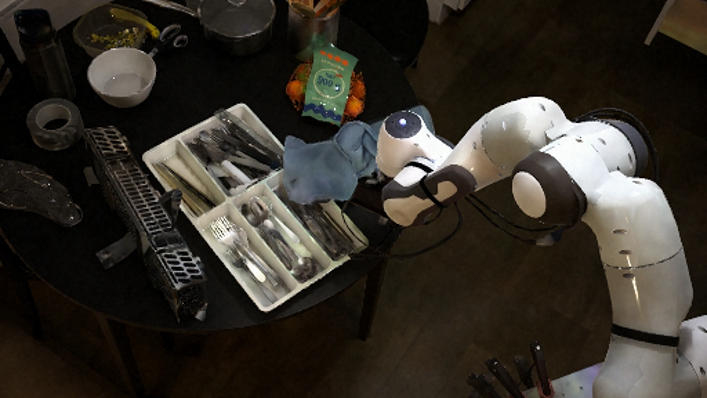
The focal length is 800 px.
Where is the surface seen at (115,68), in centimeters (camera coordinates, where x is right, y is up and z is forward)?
(-60.0, 32.9, 200.6)

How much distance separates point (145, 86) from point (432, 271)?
1.132 meters

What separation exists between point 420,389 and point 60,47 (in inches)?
54.92

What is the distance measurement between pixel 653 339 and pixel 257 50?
1.341 m

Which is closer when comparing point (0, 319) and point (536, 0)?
point (0, 319)

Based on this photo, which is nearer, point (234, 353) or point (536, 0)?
point (234, 353)

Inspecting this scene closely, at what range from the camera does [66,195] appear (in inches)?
70.18

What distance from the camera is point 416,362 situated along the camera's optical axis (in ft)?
8.037

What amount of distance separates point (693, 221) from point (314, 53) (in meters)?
1.597

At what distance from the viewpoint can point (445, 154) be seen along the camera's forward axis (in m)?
1.493

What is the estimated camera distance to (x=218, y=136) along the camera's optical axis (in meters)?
1.913

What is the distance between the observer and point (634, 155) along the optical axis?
116.1cm

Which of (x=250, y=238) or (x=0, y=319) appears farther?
(x=0, y=319)

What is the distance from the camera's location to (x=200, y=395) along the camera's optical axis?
233.5 cm

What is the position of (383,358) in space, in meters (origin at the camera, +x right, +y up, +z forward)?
(0.091, -0.490, 2.448)

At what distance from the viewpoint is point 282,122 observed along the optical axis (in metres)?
1.994

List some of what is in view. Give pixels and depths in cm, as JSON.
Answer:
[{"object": "clear bag", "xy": [36, 187], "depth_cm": 178.8}, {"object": "white cutlery tray", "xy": [189, 172], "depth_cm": 188.3}, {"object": "grey dishwasher cutlery basket", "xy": [141, 202], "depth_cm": 174.2}]

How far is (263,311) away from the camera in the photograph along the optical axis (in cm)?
170.5
